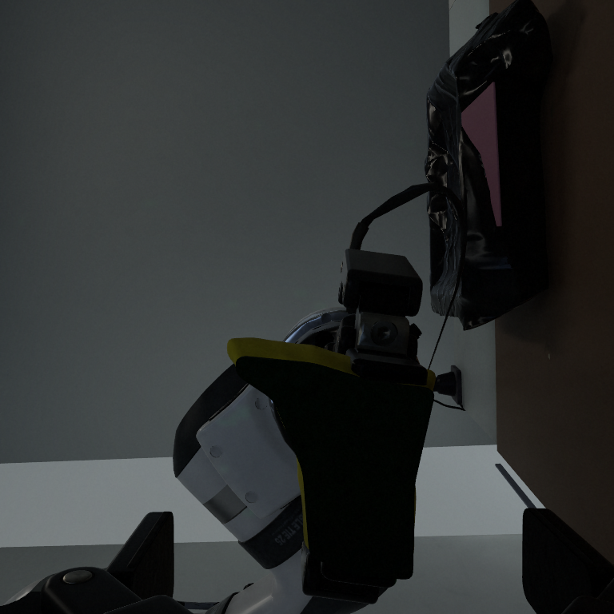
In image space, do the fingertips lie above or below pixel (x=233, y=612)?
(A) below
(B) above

B

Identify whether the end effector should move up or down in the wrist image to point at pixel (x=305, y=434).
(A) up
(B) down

A

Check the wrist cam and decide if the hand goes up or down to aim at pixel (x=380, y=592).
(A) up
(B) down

B

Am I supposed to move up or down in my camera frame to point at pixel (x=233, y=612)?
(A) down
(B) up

A

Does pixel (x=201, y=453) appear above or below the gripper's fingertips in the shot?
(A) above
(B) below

A

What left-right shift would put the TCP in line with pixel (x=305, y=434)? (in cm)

Left 1.0 cm

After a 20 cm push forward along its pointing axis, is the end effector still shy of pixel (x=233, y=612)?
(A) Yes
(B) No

A

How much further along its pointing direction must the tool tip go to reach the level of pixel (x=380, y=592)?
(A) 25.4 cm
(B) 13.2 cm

A

